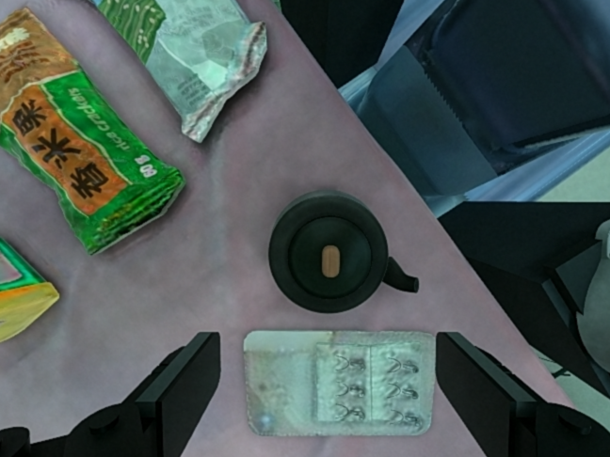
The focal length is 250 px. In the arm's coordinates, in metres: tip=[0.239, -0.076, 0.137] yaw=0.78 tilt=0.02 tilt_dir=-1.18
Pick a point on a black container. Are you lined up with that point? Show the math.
Black container: at (296, 218)
Where the gripper would land: (323, 288)
Error right in the image ≈ -0.019 m
Error up in the image ≈ 0.049 m
Image right, in the arm's axes = (cos(yaw), sin(yaw)) = (cos(0.78), sin(0.78)) = (0.711, 0.703)
Image up, in the arm's axes = (-sin(yaw), cos(yaw)) = (-0.703, 0.711)
Move = error right × image right + error up × image up = -0.019 × (0.711, 0.703) + 0.049 × (-0.703, 0.711) = (-0.048, 0.021) m
Goal = tip + move = (0.239, -0.076) + (-0.048, 0.021) = (0.191, -0.055) m
Distance to move = √((-0.048)² + 0.021²) = 0.052 m
Lined up (within 0.02 m)? 0.052 ≥ 0.02, so no
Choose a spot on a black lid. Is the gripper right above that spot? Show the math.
Black lid: at (330, 246)
Where the gripper would land: (323, 288)
Error right in the image ≈ 0.005 m
Error up in the image ≈ 0.030 m
Image right, in the arm's axes = (cos(yaw), sin(yaw)) = (cos(0.78), sin(0.78)) = (0.711, 0.703)
Image up, in the arm's axes = (-sin(yaw), cos(yaw)) = (-0.703, 0.711)
Move = error right × image right + error up × image up = 0.005 × (0.711, 0.703) + 0.030 × (-0.703, 0.711) = (-0.018, 0.025) m
Goal = tip + move = (0.239, -0.076) + (-0.018, 0.025) = (0.221, -0.051) m
Distance to move = √((-0.018)² + 0.025²) = 0.031 m
Lined up (within 0.02 m)? 0.031 ≥ 0.02, so no
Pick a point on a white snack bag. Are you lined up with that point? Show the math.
White snack bag: at (200, 77)
Where the gripper would land: (323, 288)
Error right in the image ≈ -0.098 m
Error up in the image ≈ 0.159 m
Image right, in the arm's axes = (cos(yaw), sin(yaw)) = (cos(0.78), sin(0.78)) = (0.711, 0.703)
Image up, in the arm's axes = (-sin(yaw), cos(yaw)) = (-0.703, 0.711)
Move = error right × image right + error up × image up = -0.098 × (0.711, 0.703) + 0.159 × (-0.703, 0.711) = (-0.181, 0.044) m
Goal = tip + move = (0.239, -0.076) + (-0.181, 0.044) = (0.058, -0.032) m
Distance to move = √((-0.181)² + 0.044²) = 0.186 m
Lined up (within 0.02 m)? 0.186 ≥ 0.02, so no
